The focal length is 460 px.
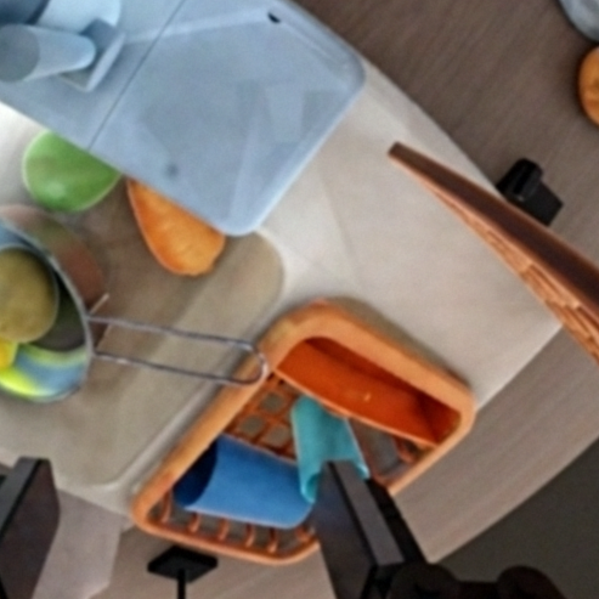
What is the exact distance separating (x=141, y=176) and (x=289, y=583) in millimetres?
566

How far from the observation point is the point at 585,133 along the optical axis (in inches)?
10.74

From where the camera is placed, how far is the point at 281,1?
101 mm

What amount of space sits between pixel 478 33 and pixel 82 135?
9.28 inches

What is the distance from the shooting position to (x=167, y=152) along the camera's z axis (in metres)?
0.115

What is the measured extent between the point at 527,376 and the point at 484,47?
0.277 m

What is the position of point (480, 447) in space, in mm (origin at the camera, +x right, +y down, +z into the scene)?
(188, 144, 423)

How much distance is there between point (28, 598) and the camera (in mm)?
68

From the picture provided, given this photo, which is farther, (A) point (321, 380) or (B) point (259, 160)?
(A) point (321, 380)

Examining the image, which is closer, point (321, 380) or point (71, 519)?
point (321, 380)

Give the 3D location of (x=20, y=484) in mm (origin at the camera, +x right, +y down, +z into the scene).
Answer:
(-57, 40, 77)

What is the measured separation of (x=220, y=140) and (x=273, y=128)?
0.015 metres

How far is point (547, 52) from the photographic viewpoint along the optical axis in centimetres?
24.0

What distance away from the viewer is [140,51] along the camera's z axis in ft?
0.327

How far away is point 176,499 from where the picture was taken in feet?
0.714

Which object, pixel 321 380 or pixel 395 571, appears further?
pixel 321 380

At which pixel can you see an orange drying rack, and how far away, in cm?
(376, 388), 21.8 cm

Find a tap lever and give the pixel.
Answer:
(13, 62)

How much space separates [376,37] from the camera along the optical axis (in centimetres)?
22.1
